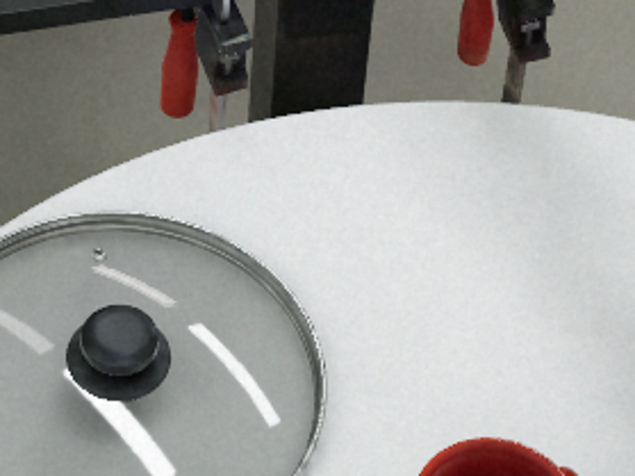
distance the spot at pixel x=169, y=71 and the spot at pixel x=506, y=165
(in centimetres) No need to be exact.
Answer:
25 centimetres
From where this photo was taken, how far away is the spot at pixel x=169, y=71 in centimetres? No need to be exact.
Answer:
171 centimetres
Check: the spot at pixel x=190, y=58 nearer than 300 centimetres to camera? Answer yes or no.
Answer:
yes
